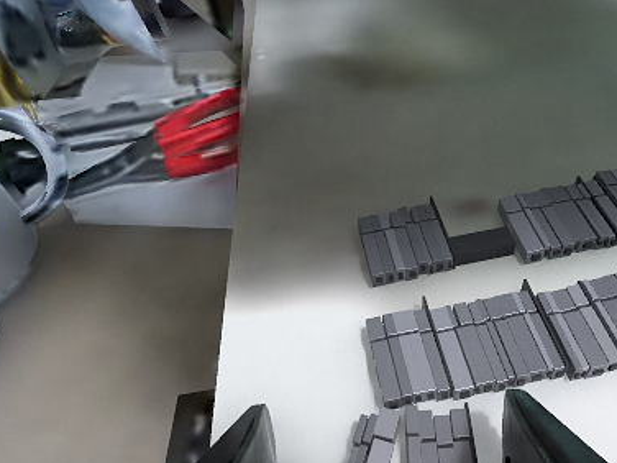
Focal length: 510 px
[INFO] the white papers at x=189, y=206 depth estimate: 336 mm
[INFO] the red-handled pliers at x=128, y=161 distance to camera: 368 mm
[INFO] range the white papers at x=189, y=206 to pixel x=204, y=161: 31 mm
